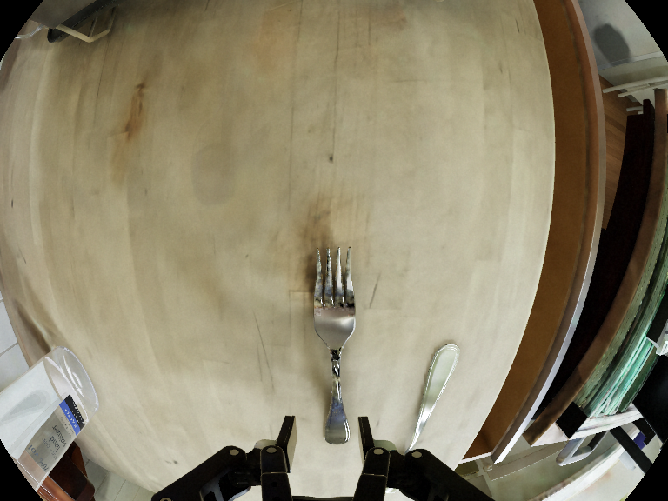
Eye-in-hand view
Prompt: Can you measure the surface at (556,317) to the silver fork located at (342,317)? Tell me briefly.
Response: About 27.6 cm.

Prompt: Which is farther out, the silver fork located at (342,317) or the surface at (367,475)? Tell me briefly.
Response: It's the silver fork located at (342,317).

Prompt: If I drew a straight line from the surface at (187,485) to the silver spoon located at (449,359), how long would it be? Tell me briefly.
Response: I'd say 17.9 cm.

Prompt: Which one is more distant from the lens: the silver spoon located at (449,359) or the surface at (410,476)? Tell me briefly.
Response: It would be the silver spoon located at (449,359).

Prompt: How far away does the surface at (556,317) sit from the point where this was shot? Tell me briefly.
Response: It's roughly 23.3 cm from the lens.

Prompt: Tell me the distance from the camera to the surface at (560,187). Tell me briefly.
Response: Looks like 23.1 cm.

